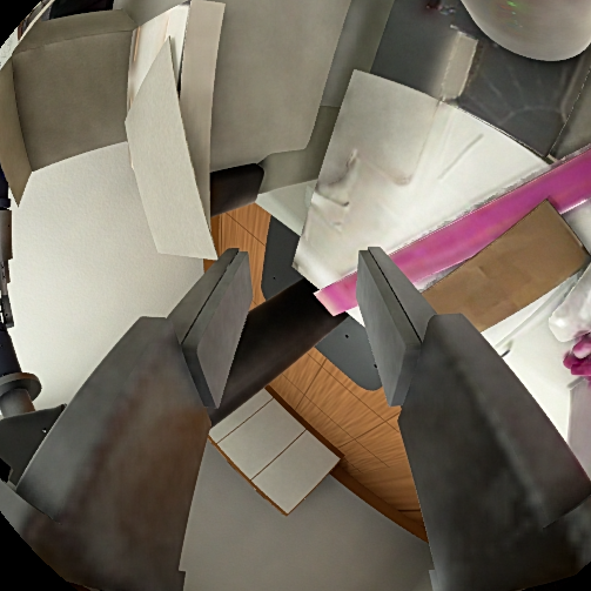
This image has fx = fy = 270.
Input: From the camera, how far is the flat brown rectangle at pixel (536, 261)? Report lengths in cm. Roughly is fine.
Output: ~11 cm
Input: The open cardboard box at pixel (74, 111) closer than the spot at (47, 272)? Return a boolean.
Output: true
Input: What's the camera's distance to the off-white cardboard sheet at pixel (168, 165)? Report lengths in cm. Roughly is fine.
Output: ~10 cm
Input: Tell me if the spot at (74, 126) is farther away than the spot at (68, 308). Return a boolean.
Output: false
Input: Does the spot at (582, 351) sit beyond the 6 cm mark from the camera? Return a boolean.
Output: true
